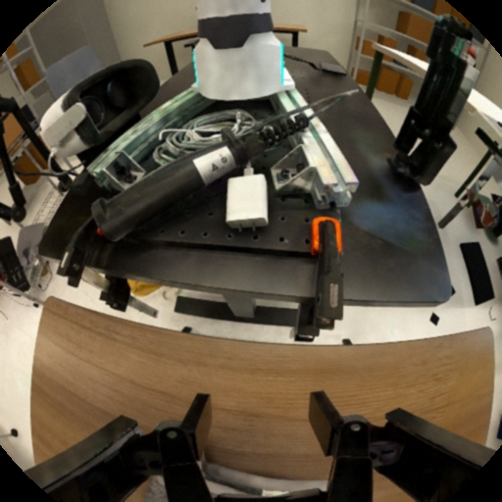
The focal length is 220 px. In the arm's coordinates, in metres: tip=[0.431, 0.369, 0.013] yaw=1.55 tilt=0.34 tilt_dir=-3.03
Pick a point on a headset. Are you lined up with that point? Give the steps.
Headset: pixel (59, 127)
Going straight down, the gripper lands at: (260, 388)
Gap right in the image ≈ -0.237 m
Gap up in the image ≈ 0.239 m
Image right, in the arm's axes = (cos(yaw), sin(yaw)) = (cos(1.55), sin(1.55)) = (0.021, 1.000)
Image up, in the arm's axes = (-sin(yaw), cos(yaw)) = (-1.000, 0.021)
Move = gap right × image right + gap up × image up = -0.237 × (0.021, 1.000) + 0.239 × (-1.000, 0.021) = (-0.244, -0.232) m
Goal = tip + move = (0.431, 0.369) + (-0.244, -0.232) = (0.187, 0.137) m
Length of the move = √((-0.244)² + (-0.232)²) = 0.337 m
Lined up (within 0.02 m)? 0.337 ≥ 0.02, so no
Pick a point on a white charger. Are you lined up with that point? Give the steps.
White charger: pixel (241, 194)
Going straight down, the gripper lands at: (260, 388)
Gap right in the image ≈ -0.015 m
Gap up in the image ≈ 0.171 m
Image right, in the arm's axes = (cos(yaw), sin(yaw)) = (cos(1.55), sin(1.55)) = (0.021, 1.000)
Image up, in the arm's axes = (-sin(yaw), cos(yaw)) = (-1.000, 0.021)
Move = gap right × image right + gap up × image up = -0.015 × (0.021, 1.000) + 0.171 × (-1.000, 0.021) = (-0.171, -0.011) m
Goal = tip + move = (0.431, 0.369) + (-0.171, -0.011) = (0.260, 0.358) m
Length of the move = √((-0.171)² + (-0.011)²) = 0.171 m
Lined up (within 0.02 m)? 0.171 ≥ 0.02, so no
